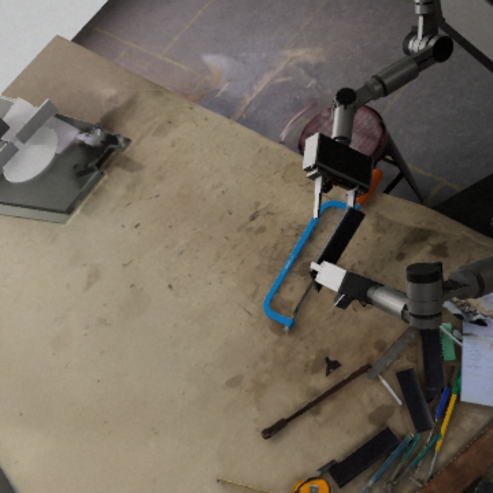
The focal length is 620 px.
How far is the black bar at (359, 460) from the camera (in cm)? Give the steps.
Real size ≈ 15.6 cm
Endpoints: (334, 480), (394, 435)
Size in pixels = √((394 − 334)² + (480 − 435)²) = 75 px
Depth = focal length × real size / size in pixels = 620 × 15.6 / 75 = 129.0 cm
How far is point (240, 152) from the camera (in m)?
1.875
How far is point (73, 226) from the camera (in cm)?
205.3
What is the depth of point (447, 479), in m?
1.197
